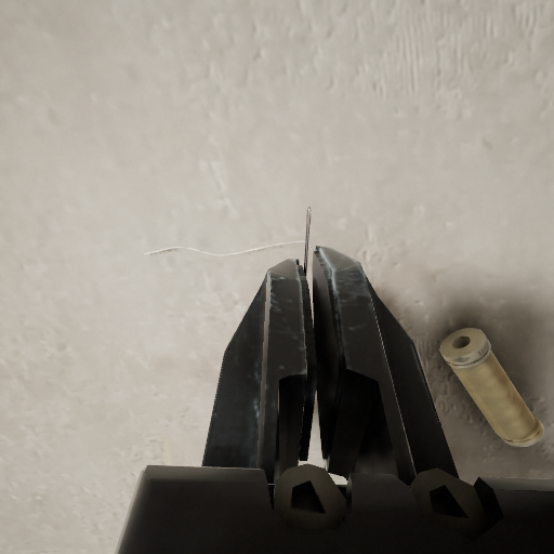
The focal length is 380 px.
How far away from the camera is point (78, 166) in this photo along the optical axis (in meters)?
0.142

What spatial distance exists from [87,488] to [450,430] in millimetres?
191

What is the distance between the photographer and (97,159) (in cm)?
14.1

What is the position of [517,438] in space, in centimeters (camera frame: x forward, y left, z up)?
(15.6, -9.8, -6.6)

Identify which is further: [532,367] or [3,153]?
[532,367]

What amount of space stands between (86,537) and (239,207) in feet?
0.702

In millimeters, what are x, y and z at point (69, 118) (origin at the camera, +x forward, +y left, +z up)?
(136, 74, 56)

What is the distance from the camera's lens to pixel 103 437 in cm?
19.3

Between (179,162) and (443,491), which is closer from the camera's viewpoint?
(443,491)

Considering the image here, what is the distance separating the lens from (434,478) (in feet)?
0.095

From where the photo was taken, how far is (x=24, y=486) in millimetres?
207

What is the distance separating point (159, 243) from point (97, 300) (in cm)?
3.8

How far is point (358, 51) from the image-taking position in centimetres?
12.7

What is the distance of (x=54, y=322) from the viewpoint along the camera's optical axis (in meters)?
0.166

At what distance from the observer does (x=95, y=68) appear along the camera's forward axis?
13.1 centimetres

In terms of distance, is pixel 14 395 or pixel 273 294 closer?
pixel 273 294

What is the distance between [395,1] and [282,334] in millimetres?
117
